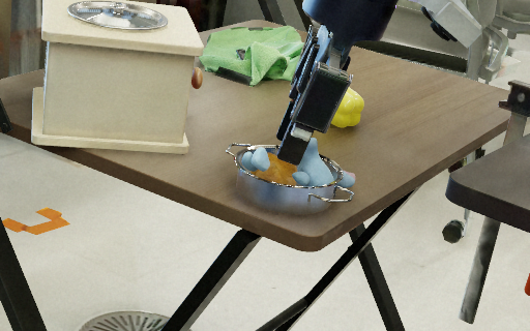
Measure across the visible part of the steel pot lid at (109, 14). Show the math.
Physical span: about 9.8 cm
Edge pixels: (67, 9), (168, 21)
Apparent span = sqrt((168 - 67)^2 + (21 - 9)^2) = 102 px
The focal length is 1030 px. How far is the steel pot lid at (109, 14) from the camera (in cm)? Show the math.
Depth = focal length * physical span / apparent span = 1030 * 9.8 / 102 = 99.0 cm
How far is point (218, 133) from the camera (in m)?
1.076
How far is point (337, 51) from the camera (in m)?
0.866
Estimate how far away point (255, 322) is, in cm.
213.3
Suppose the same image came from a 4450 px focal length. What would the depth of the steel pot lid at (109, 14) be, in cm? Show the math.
Depth = focal length * physical span / apparent span = 4450 * 9.8 / 102 = 427.5 cm
